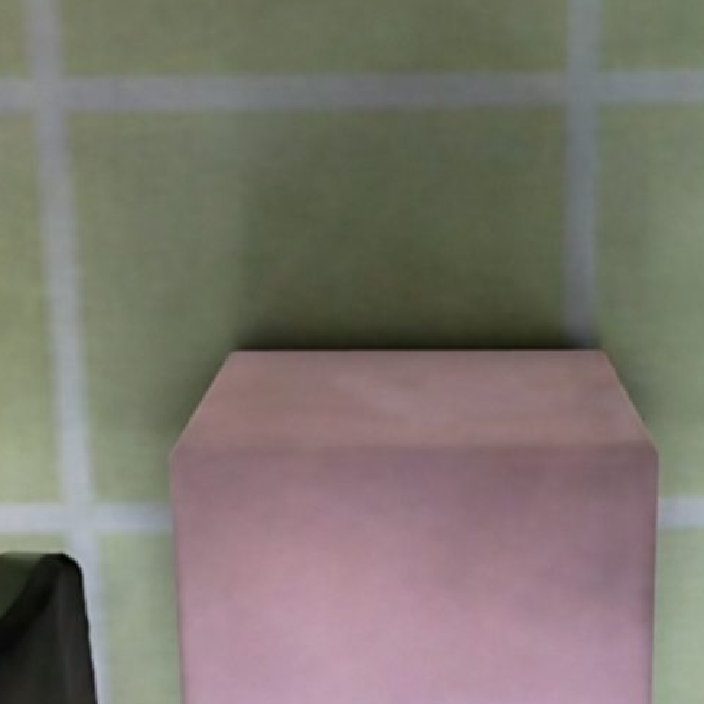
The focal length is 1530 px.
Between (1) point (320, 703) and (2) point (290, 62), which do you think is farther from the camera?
(2) point (290, 62)

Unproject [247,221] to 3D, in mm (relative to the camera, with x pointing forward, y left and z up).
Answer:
(141, 9, 12)

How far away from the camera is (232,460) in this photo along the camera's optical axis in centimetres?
10.9

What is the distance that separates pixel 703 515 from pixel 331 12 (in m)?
0.058

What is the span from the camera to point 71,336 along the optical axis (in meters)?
0.143

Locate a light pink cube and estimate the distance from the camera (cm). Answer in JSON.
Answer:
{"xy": [368, 525], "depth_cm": 10.9}

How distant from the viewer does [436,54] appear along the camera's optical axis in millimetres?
137

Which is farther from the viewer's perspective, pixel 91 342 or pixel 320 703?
pixel 91 342

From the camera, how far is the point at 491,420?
0.378ft

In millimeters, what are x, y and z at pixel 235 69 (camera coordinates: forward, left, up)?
(138, 10, 25)

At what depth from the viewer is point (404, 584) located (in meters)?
0.110

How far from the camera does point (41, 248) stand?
14.2cm

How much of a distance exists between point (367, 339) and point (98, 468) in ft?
0.093

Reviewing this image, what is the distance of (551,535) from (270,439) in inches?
0.85

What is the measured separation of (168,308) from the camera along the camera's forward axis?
143mm

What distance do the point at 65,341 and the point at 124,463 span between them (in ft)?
0.042

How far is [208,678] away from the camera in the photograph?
4.41 inches

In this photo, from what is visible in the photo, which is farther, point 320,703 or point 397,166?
point 397,166
